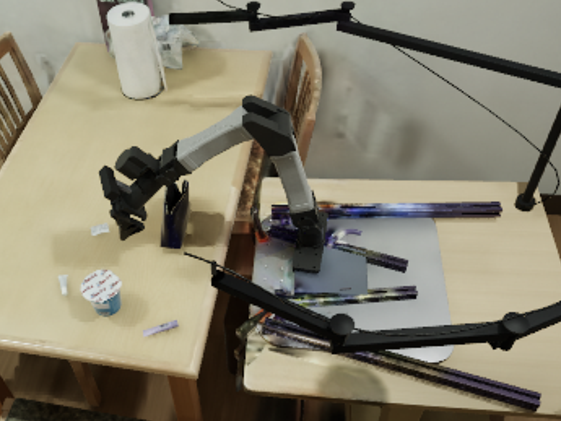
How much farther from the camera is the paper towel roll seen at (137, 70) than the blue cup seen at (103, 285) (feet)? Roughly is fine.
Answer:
2 feet
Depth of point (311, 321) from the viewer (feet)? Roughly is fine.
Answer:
3 feet
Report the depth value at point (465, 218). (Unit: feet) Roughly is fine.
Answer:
6 feet
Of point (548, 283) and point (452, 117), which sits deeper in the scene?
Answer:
Point (452, 117)
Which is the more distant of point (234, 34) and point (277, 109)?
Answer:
Point (234, 34)
